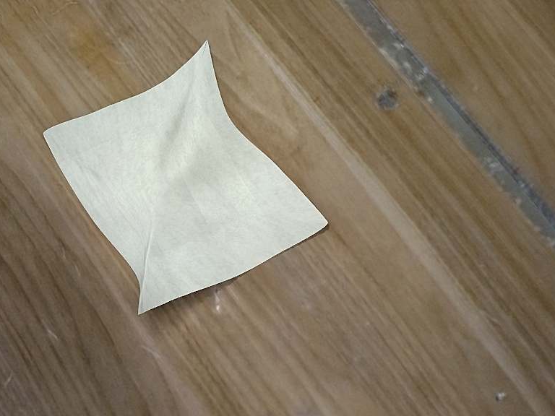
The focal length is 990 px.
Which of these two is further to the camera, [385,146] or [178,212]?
[385,146]

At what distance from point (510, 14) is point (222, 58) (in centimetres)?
21.1

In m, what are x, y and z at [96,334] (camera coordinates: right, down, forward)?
(-0.109, 0.076, 0.597)

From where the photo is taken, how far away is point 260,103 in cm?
66.8

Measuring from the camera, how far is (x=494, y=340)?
0.62m

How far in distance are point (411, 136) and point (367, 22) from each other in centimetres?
9.3

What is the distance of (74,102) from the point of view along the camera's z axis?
0.66 metres

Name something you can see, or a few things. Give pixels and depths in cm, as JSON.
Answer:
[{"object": "white tissue", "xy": [177, 148], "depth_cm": 64.4}]

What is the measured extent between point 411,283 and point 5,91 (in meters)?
0.29

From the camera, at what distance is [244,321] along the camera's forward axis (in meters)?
0.61

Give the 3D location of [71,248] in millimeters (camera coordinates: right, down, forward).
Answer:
(-129, 25, 617)

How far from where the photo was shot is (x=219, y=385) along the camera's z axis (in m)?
0.59

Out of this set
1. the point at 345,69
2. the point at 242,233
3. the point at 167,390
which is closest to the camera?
the point at 167,390

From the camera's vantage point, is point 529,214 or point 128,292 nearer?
point 128,292

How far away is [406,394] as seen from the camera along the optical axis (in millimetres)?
601

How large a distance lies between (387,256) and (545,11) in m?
0.23

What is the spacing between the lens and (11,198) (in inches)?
24.62

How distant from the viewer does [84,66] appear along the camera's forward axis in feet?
2.19
